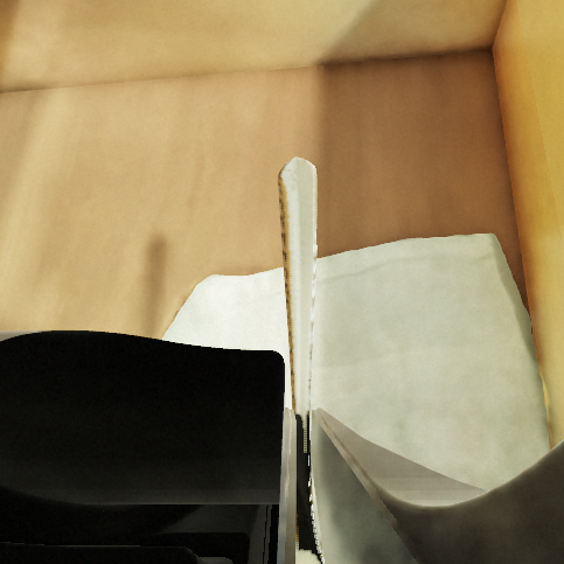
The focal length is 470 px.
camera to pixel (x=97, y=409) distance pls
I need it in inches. 0.8 in.
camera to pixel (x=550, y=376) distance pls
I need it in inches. 8.5 in.
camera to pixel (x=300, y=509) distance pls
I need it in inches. 4.6 in.
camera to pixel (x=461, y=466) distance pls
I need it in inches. 8.6 in.
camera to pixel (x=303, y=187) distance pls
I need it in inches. 6.1 in.
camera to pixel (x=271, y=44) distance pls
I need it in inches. 12.0 in.
